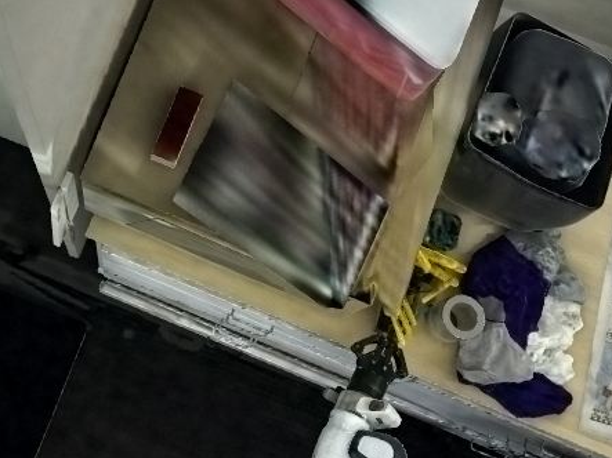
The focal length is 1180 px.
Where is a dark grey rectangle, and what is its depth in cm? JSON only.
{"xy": [296, 185], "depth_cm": 231.8}
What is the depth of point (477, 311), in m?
2.459
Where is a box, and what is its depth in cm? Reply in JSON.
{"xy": [336, 97], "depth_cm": 237.2}
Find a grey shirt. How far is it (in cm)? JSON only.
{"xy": [495, 360], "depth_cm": 250.7}
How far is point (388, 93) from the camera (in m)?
2.381
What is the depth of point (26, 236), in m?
3.456
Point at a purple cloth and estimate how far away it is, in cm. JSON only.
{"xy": [513, 297], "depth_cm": 252.7}
